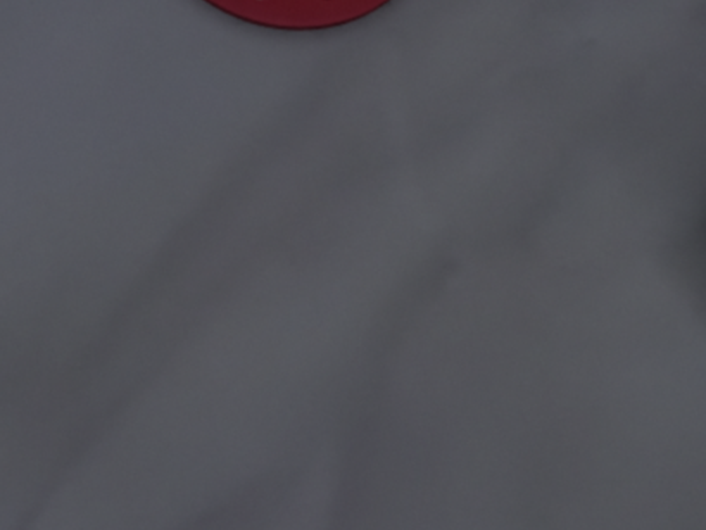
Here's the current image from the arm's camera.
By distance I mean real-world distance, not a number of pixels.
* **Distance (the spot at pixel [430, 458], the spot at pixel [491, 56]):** 16.1 cm
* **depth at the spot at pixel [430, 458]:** 45.0 cm
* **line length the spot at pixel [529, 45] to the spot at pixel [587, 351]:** 12.4 cm
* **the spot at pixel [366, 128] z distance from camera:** 49.6 cm
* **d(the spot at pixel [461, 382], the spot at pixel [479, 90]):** 11.6 cm
